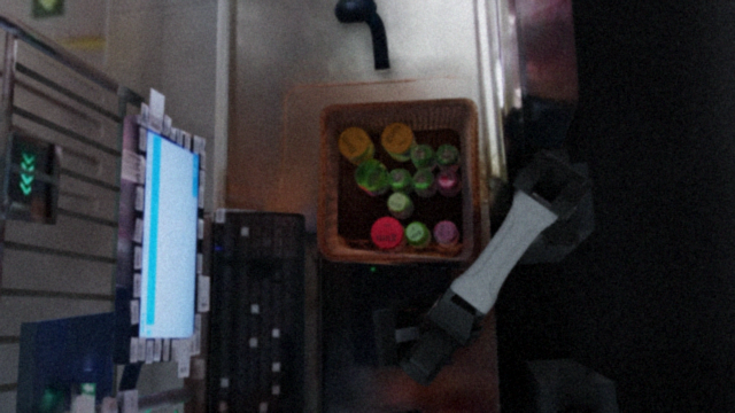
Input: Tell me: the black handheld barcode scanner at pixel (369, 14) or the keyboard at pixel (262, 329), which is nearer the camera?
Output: the keyboard
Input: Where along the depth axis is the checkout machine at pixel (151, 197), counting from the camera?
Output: 3.2 feet
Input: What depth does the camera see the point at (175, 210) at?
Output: 3.4 feet
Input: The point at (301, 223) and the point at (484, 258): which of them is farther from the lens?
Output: the point at (301, 223)
